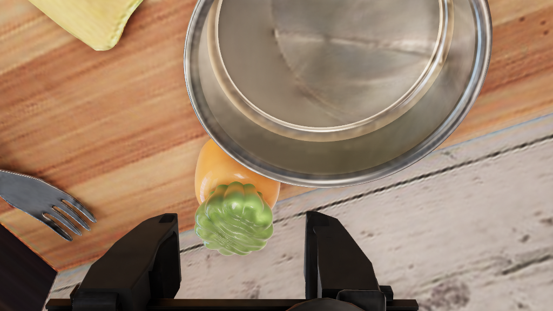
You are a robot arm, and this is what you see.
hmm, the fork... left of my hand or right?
Left
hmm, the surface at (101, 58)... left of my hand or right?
Left
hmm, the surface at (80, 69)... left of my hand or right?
Left
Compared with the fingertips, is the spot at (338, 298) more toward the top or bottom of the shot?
Bottom
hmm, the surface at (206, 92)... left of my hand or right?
Left
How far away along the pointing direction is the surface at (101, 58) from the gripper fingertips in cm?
4.2 centimeters
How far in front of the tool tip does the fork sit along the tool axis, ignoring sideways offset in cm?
6.1 centimeters
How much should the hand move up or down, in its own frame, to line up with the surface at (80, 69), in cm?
Up 5.4 centimeters
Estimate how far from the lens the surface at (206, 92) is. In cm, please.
16.9 centimeters
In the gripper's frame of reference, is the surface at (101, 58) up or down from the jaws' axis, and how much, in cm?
Up 5.9 centimeters
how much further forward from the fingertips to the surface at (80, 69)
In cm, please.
4.3 centimeters
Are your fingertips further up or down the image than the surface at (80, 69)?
Down
